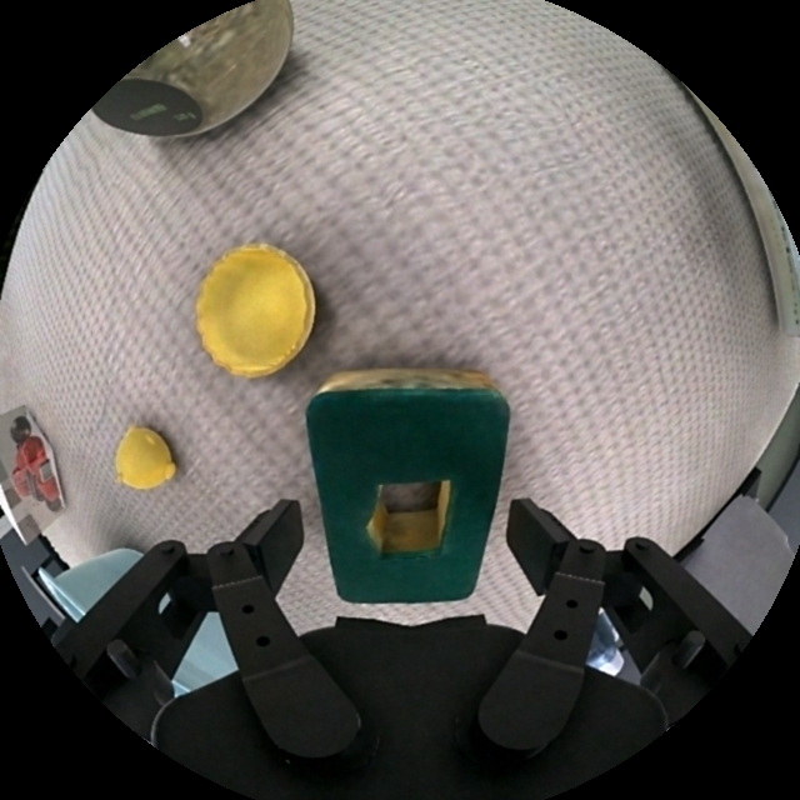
* **fingertip offset to the surface at (x=574, y=323):** Right by 0.076 m / up by 0.083 m / forward by 0.006 m
* **fingertips to the surface at (x=163, y=513) along approach axis:** 0.030 m
* **horizontal and vertical end effector correction for the surface at (x=188, y=419):** Left by 0.113 m / up by 0.037 m
* **forward distance from the fingertips along the approach axis to the surface at (x=188, y=419):** 0.015 m
* **horizontal and vertical end effector correction for the surface at (x=163, y=513):** Left by 0.169 m / down by 0.034 m
